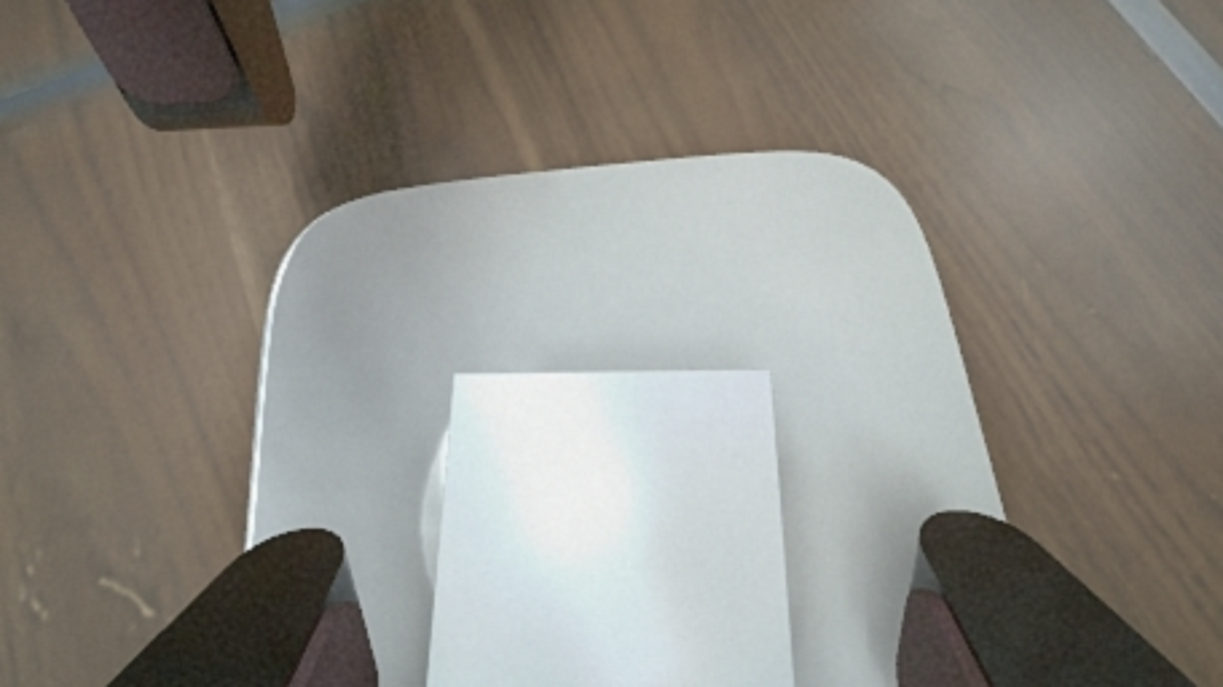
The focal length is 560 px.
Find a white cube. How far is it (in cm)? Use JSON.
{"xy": [561, 623], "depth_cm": 10.3}
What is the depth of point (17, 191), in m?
0.208
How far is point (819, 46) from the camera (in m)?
0.223
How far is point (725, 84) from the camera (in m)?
0.219
